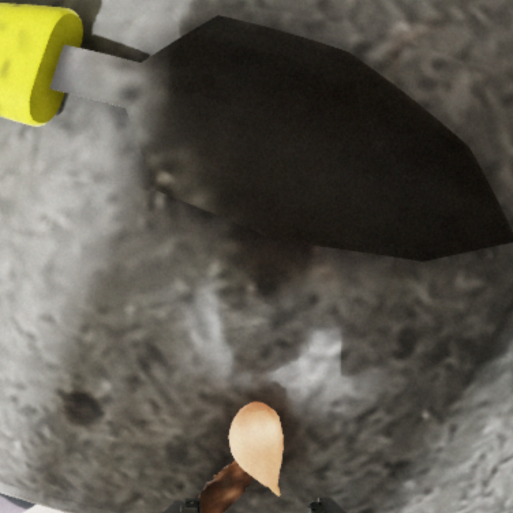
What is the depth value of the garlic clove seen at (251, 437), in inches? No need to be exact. 4
